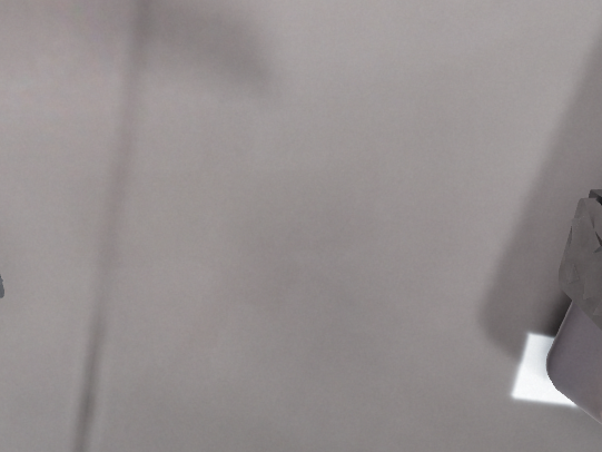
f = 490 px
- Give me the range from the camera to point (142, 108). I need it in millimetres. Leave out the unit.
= 118
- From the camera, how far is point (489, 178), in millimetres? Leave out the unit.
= 133
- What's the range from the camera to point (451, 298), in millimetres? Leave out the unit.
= 138
